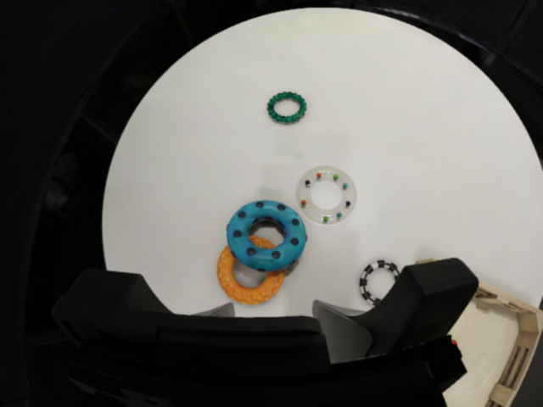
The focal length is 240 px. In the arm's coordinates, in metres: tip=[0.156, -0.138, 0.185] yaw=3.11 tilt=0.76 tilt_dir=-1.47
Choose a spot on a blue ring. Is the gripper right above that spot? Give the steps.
Blue ring: pixel (282, 259)
Spot straight below the gripper: (286, 291)
Offset right in the image ≈ 0.000 m
Offset up in the image ≈ 0.038 m
Image right, in the arm's axes = (cos(yaw), sin(yaw)) = (cos(3.11), sin(3.11)) = (-1.000, 0.032)
Image up, in the arm's axes = (-sin(yaw), cos(yaw)) = (-0.032, -1.000)
Move = offset right × image right + offset up × image up = 0.000 × (-1.000, 0.032) + 0.038 × (-0.032, -1.000) = (-0.001, -0.038) m
Goal = tip + move = (0.156, -0.138) + (-0.001, -0.038) = (0.155, -0.176) m
Length of the move = √((-0.001)² + (-0.038)²) = 0.038 m
Lined up (within 0.02 m)? 0.038 ≥ 0.02, so no
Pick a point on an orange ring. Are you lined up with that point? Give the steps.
Orange ring: pixel (236, 293)
Spot straight below the gripper: (286, 291)
Offset right in the image ≈ -0.060 m
Offset up in the image ≈ -0.002 m
Image right, in the arm's axes = (cos(yaw), sin(yaw)) = (cos(3.11), sin(3.11)) = (-1.000, 0.032)
Image up, in the arm's axes = (-sin(yaw), cos(yaw)) = (-0.032, -1.000)
Move = offset right × image right + offset up × image up = -0.060 × (-1.000, 0.032) + (-0.002) × (-0.032, -1.000) = (0.060, 0.000) m
Goal = tip + move = (0.156, -0.138) + (0.060, 0.000) = (0.216, -0.138) m
Length of the move = √(0.060² + 0.000²) = 0.060 m
Lined up (within 0.02 m)? 0.060 ≥ 0.02, so no
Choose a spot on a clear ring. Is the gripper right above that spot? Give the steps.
Clear ring: pixel (304, 192)
Spot straight below the gripper: (286, 291)
Offset right in the image ≈ 0.028 m
Offset up in the image ≈ 0.124 m
Image right, in the arm's axes = (cos(yaw), sin(yaw)) = (cos(3.11), sin(3.11)) = (-1.000, 0.032)
Image up, in the arm's axes = (-sin(yaw), cos(yaw)) = (-0.032, -1.000)
Move = offset right × image right + offset up × image up = 0.028 × (-1.000, 0.032) + 0.124 × (-0.032, -1.000) = (-0.032, -0.123) m
Goal = tip + move = (0.156, -0.138) + (-0.032, -0.123) = (0.124, -0.261) m
Length of the move = √((-0.032)² + (-0.123)²) = 0.127 m
Lined up (within 0.02 m)? 0.127 ≥ 0.02, so no
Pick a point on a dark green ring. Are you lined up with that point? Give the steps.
Dark green ring: pixel (299, 101)
Spot straight below the gripper: (286, 291)
Offset right in the image ≈ 0.035 m
Offset up in the image ≈ 0.284 m
Image right, in the arm's axes = (cos(yaw), sin(yaw)) = (cos(3.11), sin(3.11)) = (-1.000, 0.032)
Image up, in the arm's axes = (-sin(yaw), cos(yaw)) = (-0.032, -1.000)
Move = offset right × image right + offset up × image up = 0.035 × (-1.000, 0.032) + 0.284 × (-0.032, -1.000) = (-0.044, -0.283) m
Goal = tip + move = (0.156, -0.138) + (-0.044, -0.283) = (0.112, -0.421) m
Length of the move = √((-0.044)² + (-0.283)²) = 0.286 m
Lined up (within 0.02 m)? 0.286 ≥ 0.02, so no
